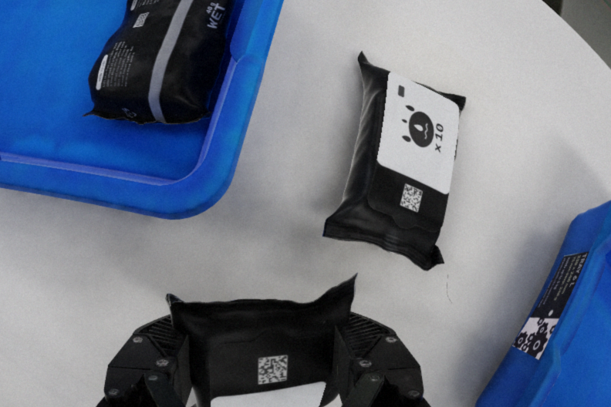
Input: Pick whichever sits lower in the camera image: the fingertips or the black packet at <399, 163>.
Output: the fingertips
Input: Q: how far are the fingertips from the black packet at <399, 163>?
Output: 0.115m
